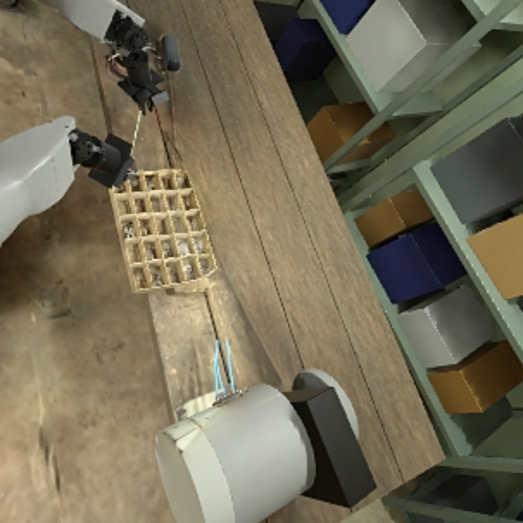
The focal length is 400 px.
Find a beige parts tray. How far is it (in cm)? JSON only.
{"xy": [189, 221], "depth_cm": 110.5}
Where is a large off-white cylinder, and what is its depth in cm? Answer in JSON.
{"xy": [226, 473], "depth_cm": 67.2}
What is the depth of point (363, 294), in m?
1.237
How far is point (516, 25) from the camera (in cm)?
120.1
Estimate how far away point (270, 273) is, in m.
1.138
